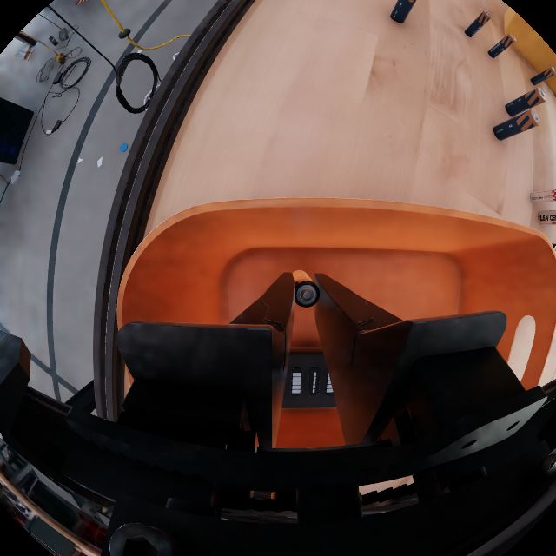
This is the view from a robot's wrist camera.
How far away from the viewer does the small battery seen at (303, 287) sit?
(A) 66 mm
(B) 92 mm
B
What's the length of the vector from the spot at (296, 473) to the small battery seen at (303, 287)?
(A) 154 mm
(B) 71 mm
B
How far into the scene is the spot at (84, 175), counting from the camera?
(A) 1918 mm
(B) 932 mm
B
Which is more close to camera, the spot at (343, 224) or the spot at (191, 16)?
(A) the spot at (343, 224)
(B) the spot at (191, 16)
A
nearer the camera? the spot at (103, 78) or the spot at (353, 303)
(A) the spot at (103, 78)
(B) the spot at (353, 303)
B
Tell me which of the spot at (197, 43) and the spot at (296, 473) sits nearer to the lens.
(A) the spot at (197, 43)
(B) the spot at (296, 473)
B
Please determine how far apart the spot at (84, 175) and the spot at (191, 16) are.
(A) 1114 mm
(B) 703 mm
A
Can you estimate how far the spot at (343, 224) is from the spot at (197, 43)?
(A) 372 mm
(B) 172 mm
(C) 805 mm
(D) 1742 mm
B
